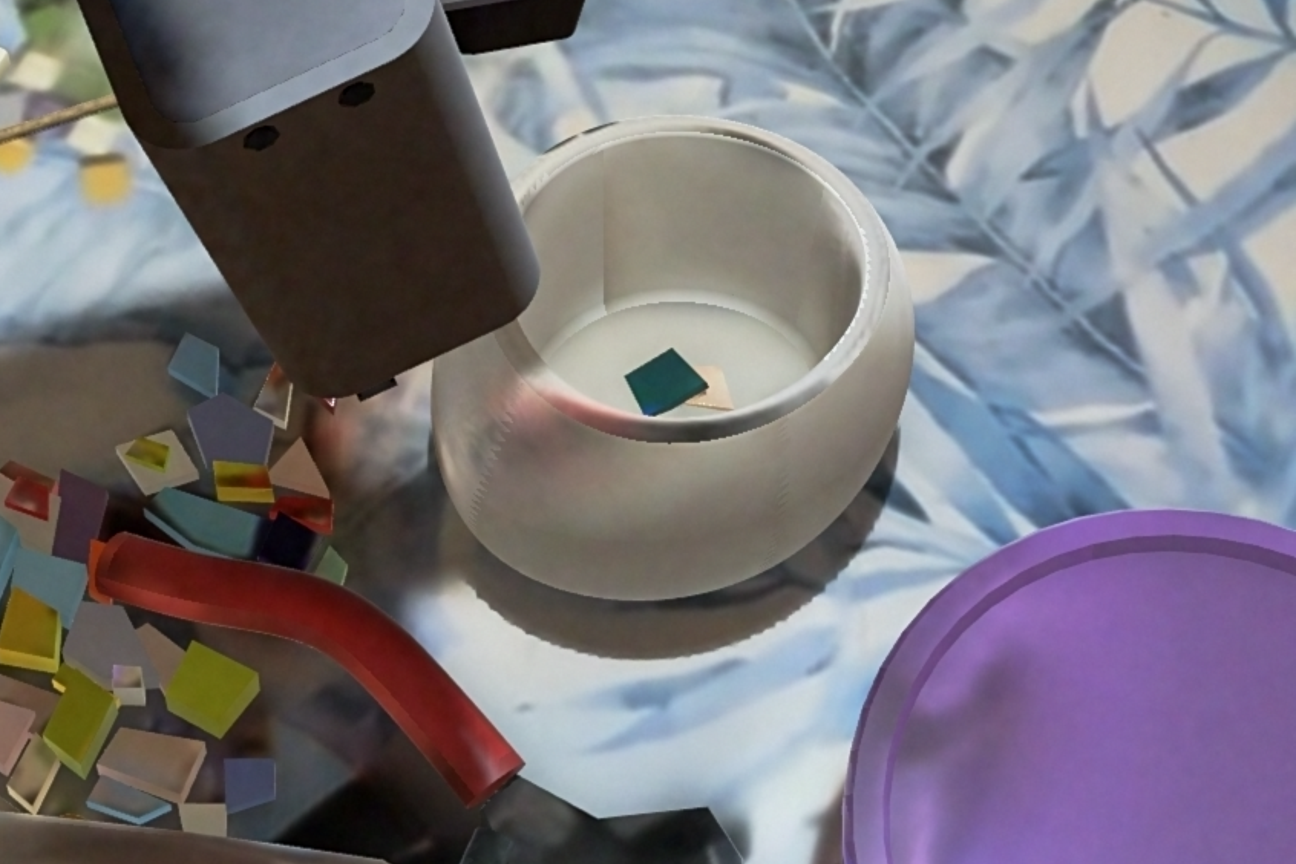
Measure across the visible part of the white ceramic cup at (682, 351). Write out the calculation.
True size ≈ 11.4 cm
Opposite edges: (577, 593), (777, 134)
Size in pixels = √((777 − 577)² + (593 − 134)²) = 501 px
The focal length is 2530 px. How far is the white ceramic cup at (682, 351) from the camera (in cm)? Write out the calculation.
Distance = focal length × true size ÷ size in pixels = 2530 × 11.4 ÷ 501 = 57.6 cm
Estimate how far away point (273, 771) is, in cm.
57.5
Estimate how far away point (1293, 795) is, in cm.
51.6
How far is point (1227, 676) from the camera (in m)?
0.53
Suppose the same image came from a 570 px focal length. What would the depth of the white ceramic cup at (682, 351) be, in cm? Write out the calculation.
Distance = focal length × true size ÷ size in pixels = 570 × 11.4 ÷ 501 = 13.0 cm
